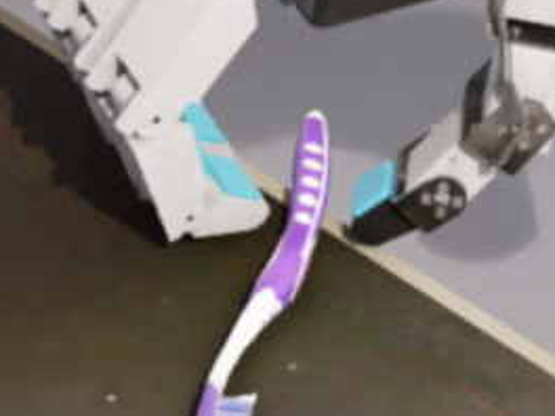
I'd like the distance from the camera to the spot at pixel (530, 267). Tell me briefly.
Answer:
1.94 m.
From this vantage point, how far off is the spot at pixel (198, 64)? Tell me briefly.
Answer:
It's 0.48 m away.
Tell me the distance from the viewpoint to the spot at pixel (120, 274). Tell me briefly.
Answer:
I'd estimate 0.54 m.
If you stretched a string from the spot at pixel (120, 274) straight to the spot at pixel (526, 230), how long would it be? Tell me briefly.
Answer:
I get 1.52 m.
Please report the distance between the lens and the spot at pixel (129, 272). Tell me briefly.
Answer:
It's about 0.54 m away.
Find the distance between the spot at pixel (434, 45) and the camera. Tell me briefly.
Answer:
The depth is 2.35 m.
